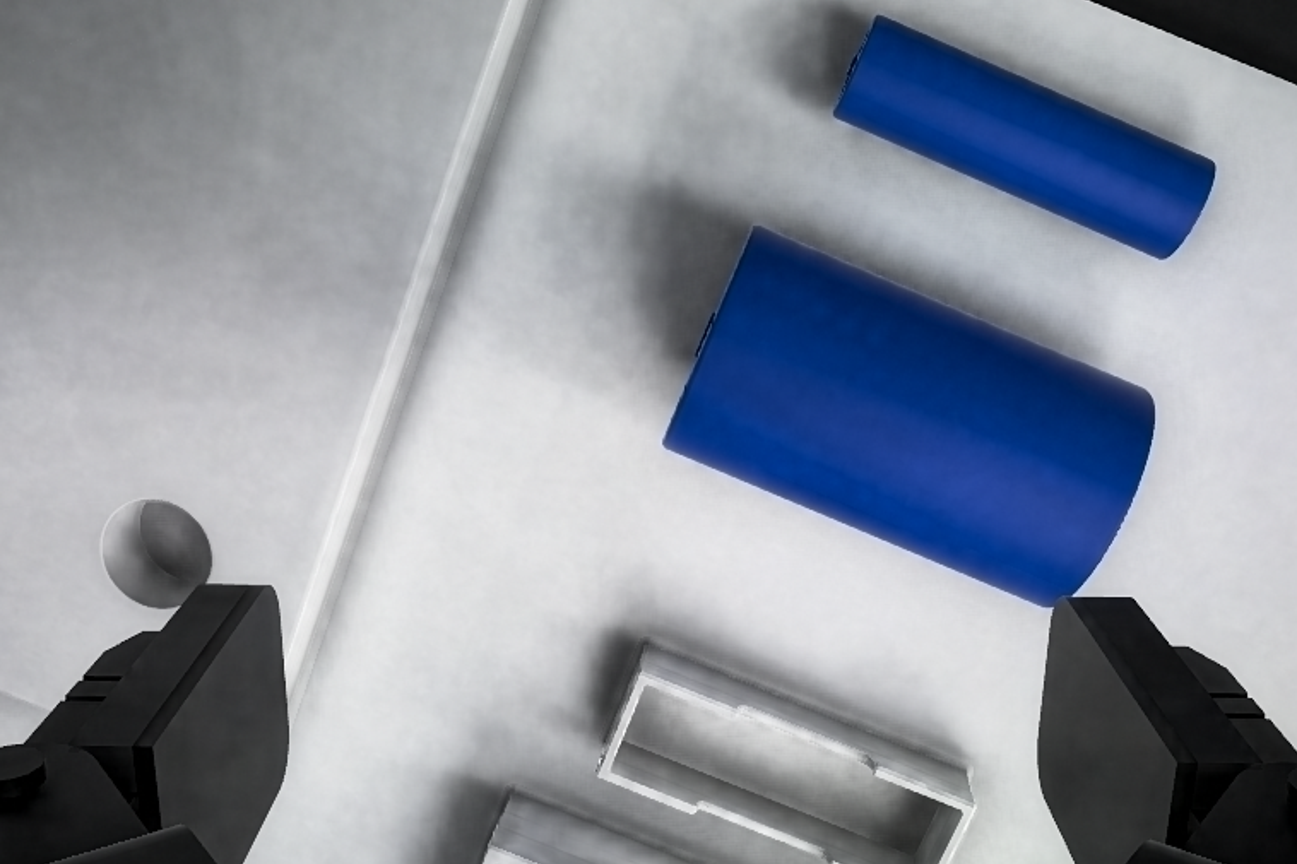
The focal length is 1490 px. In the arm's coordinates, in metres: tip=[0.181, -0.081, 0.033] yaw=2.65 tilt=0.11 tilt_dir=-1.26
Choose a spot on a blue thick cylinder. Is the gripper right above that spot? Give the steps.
Blue thick cylinder: pixel (810, 361)
Spot straight below the gripper: (704, 496)
Gap right in the image ≈ 0.015 m
Gap up in the image ≈ 0.025 m
Image right, in the arm's axes = (cos(yaw), sin(yaw)) = (cos(2.65), sin(2.65)) = (-0.882, 0.472)
Image up, in the arm's axes = (-sin(yaw), cos(yaw)) = (-0.472, -0.882)
Move = gap right × image right + gap up × image up = 0.015 × (-0.882, 0.472) + 0.025 × (-0.472, -0.882) = (-0.025, -0.015) m
Goal = tip + move = (0.181, -0.081) + (-0.025, -0.015) = (0.156, -0.096) m
Length of the move = √((-0.025)² + (-0.015)²) = 0.029 m
Lined up (within 0.02 m)? 0.029 ≥ 0.02, so no
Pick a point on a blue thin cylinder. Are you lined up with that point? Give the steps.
Blue thin cylinder: pixel (919, 103)
Spot straight below the gripper: (704, 496)
Gap right in the image ≈ 0.028 m
Gap up in the image ≈ 0.057 m
Image right, in the arm's axes = (cos(yaw), sin(yaw)) = (cos(2.65), sin(2.65)) = (-0.882, 0.472)
Image up, in the arm's axes = (-sin(yaw), cos(yaw)) = (-0.472, -0.882)
Move = gap right × image right + gap up × image up = 0.028 × (-0.882, 0.472) + 0.057 × (-0.472, -0.882) = (-0.052, -0.037) m
Goal = tip + move = (0.181, -0.081) + (-0.052, -0.037) = (0.129, -0.118) m
Length of the move = √((-0.052)² + (-0.037)²) = 0.064 m
Lined up (within 0.02 m)? 0.064 ≥ 0.02, so no
